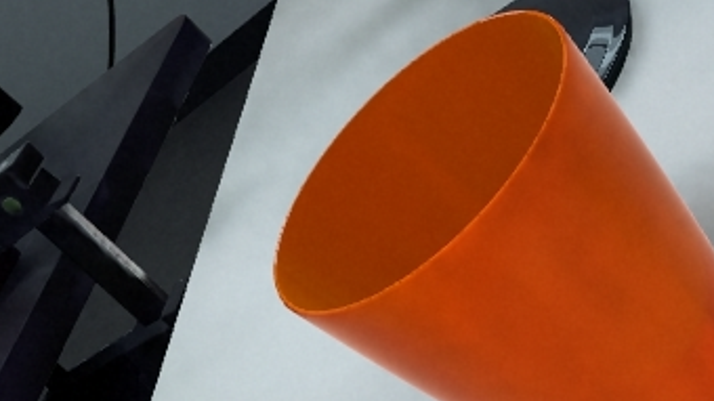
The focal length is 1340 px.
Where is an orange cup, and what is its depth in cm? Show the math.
Position in the image: (568, 309)
Opposite edges: (393, 375), (669, 178)
Span in pixels = √((669 − 393)² + (375 − 178)²) = 339 px
Physical span ≈ 6.5 cm
Depth = focal length × physical span ÷ span in pixels = 1340 × 6.5 ÷ 339 = 25.7 cm
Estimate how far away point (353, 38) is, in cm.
60.1
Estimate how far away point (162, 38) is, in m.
0.70
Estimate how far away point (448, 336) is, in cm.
24.2
